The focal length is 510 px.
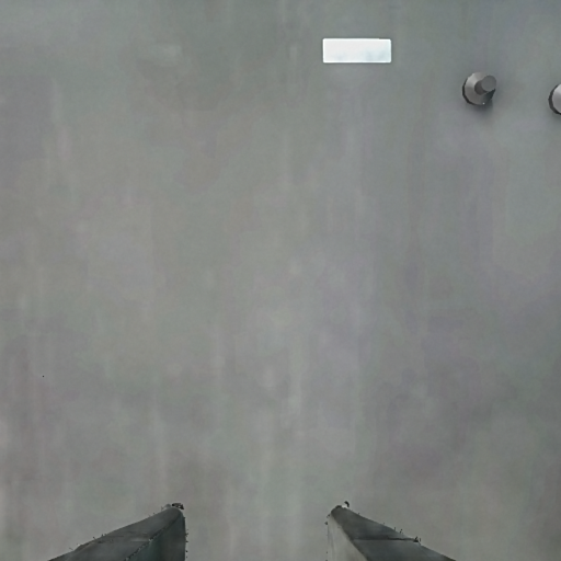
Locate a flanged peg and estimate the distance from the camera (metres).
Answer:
(474,87), 0.136 metres

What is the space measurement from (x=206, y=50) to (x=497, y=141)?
83mm

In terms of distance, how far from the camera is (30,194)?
143 mm

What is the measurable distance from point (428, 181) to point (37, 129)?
10.9 cm

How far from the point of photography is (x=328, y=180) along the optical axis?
0.469 feet

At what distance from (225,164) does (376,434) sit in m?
0.091

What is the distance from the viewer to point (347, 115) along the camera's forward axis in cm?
14.0

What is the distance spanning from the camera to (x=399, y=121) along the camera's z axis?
0.461ft

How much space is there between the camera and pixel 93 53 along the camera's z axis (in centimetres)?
13.7

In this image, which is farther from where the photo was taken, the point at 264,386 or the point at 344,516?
the point at 264,386

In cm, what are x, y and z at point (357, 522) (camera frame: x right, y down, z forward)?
(1.5, 4.7, 9.9)

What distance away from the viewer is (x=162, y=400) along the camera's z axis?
0.503 feet

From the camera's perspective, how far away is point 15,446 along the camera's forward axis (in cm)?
15.6

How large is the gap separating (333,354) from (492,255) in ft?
0.176

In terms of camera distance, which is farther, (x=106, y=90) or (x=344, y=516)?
(x=106, y=90)

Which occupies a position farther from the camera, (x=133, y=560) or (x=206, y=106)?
(x=206, y=106)

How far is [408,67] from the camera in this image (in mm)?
138

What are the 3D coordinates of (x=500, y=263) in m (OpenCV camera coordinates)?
(0.063, -0.005, 0.147)
